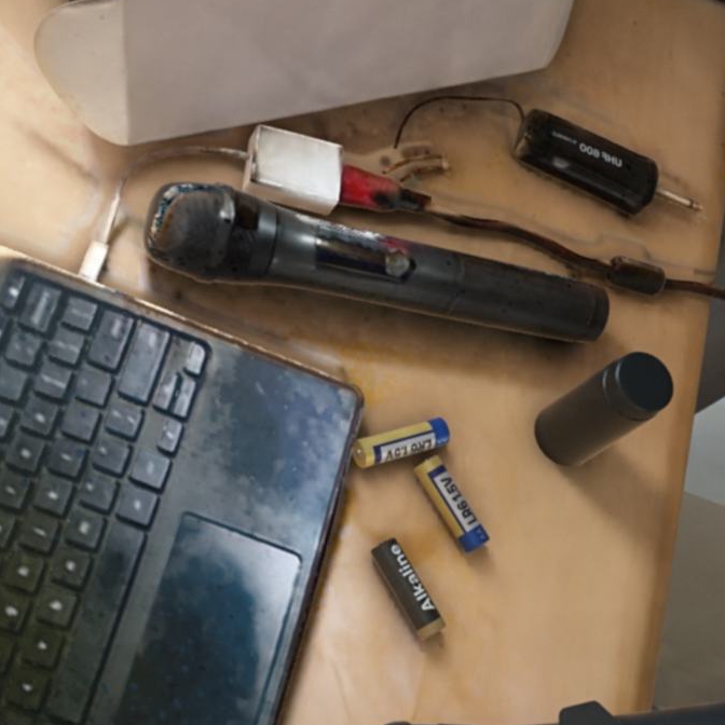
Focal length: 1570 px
Pick the nearer of the black wireless receiver at <570, 155> and point <114, 495>.
Answer:
point <114, 495>
If you measured straight from the black wireless receiver at <570, 155> to the black battery cover at <593, 423> with a ruler, what would you get? Give it in centimetres. Round it. Digits only.
Answer:
17
Tell me the distance from the viewpoint to the white cardboard box at <287, 4>. Give it in centimetres. Round it. Digits only.
Answer:
79
